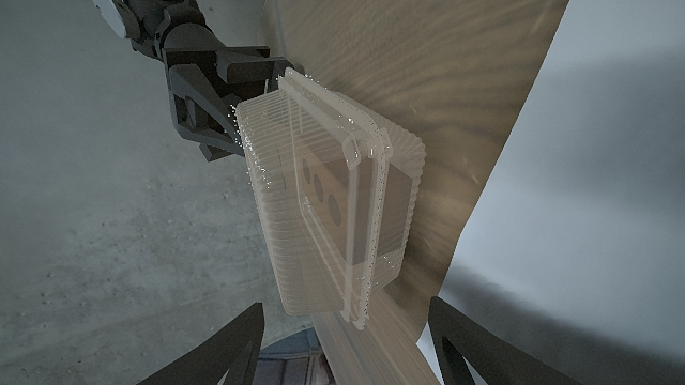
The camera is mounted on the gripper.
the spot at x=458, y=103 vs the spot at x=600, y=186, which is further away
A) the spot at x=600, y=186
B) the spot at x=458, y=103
B
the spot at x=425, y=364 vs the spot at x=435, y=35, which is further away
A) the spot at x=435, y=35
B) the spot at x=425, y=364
B
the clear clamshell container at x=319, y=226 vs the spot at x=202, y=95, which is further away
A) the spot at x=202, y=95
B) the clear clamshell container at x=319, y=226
A
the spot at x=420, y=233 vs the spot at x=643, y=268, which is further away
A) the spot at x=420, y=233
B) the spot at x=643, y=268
A
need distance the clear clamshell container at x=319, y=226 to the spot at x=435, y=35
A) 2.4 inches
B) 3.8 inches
B
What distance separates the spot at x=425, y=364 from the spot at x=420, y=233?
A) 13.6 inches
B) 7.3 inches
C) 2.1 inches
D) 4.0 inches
D
